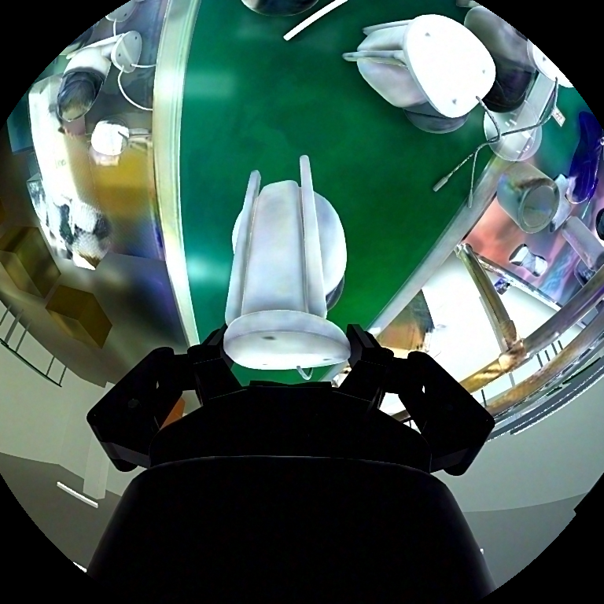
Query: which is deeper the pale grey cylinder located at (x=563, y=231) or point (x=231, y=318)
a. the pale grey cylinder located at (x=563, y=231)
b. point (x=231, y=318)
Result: a
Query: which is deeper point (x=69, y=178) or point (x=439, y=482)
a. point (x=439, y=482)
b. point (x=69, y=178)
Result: b
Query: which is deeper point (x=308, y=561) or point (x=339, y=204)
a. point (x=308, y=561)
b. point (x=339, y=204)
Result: b
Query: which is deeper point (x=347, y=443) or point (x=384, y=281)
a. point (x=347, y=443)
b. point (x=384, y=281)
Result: b
